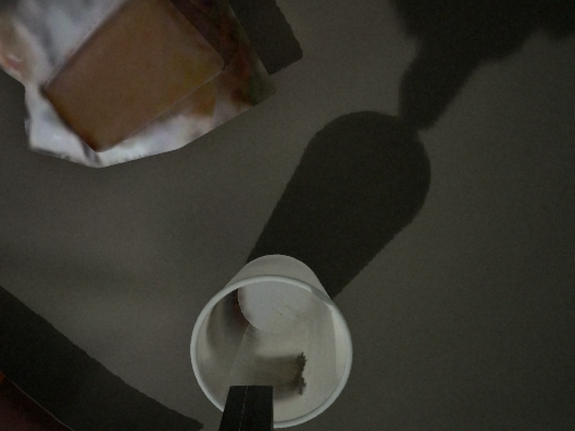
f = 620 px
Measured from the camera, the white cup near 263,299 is 26.2 cm away.
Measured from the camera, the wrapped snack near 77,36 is 22.2 cm away.
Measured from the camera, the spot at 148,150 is 23.2 cm away.
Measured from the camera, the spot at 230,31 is 22.5 cm away.
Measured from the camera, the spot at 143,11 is 21.5 cm away.
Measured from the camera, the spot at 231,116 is 23.1 cm away.
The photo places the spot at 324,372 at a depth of 21.7 cm.
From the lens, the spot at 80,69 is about 21.9 cm away.
